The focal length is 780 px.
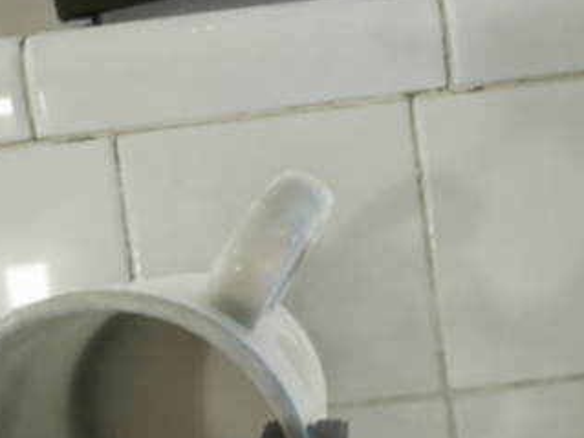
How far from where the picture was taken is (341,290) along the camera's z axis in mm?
292

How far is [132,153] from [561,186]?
0.160 meters

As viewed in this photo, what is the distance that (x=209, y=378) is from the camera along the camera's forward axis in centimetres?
24.5

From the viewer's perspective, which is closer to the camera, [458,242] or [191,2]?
[458,242]

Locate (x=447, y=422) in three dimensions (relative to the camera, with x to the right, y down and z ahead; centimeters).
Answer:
(5.9, 7.7, 28.9)

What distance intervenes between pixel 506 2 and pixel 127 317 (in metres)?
0.176

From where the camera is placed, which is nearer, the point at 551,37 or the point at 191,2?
the point at 551,37

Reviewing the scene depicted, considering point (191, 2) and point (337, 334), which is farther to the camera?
point (191, 2)

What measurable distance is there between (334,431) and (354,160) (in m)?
0.147

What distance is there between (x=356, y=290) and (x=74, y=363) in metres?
0.105

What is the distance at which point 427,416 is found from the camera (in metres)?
0.289

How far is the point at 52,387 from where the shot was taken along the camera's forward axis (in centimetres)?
22.5

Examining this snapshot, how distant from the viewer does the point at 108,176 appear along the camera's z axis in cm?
29.7

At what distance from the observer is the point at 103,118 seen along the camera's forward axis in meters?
0.297

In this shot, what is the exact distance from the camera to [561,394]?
0.940 feet

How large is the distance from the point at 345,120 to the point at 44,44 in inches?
4.51

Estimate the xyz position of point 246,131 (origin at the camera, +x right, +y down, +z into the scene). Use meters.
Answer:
(-0.017, -0.033, 0.295)

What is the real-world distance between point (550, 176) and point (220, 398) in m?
0.146

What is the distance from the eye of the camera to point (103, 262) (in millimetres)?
296

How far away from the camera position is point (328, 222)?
0.292 m

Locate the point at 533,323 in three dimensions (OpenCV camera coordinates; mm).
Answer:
(91, 39, 287)
